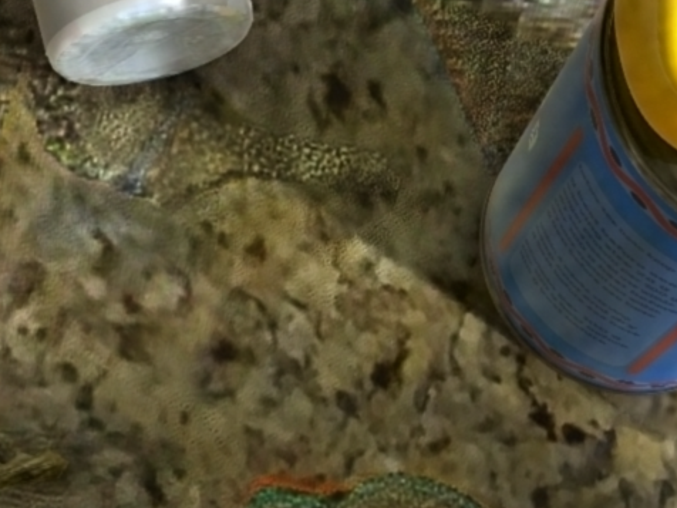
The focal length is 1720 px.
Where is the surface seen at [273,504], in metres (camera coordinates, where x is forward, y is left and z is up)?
(0.399, 0.015, -0.058)

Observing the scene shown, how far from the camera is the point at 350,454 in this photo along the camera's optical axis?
0.41 meters

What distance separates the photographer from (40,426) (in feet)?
1.30

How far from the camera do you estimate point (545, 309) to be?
39.4 centimetres

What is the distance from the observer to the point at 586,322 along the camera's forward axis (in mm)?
382

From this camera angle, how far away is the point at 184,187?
1.379ft

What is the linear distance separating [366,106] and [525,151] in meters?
0.06

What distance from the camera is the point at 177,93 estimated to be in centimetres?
42.8

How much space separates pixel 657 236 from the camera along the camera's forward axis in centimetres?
32.9

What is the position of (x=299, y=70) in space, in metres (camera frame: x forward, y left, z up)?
(0.434, 0.010, 0.046)

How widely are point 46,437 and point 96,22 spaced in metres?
0.10

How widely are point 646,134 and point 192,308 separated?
0.440 ft

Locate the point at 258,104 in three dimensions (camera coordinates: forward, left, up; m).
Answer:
(0.429, 0.020, 0.037)

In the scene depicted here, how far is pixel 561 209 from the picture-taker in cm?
35.8

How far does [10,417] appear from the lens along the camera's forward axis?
398 millimetres
